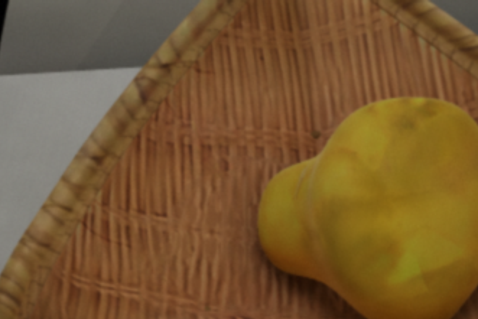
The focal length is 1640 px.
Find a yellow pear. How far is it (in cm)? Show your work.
Location: (429, 225)
Edge pixels: (338, 294), (449, 102)
Apparent span = √((449 - 338)² + (294 - 102)²) = 222 px
Real span ≈ 7.0 cm
Distance from the camera = focal length × real span / apparent span = 1640 × 7.0 / 222 = 51.7 cm
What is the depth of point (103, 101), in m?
0.739
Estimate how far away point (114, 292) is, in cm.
54.0
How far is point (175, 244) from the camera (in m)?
0.567
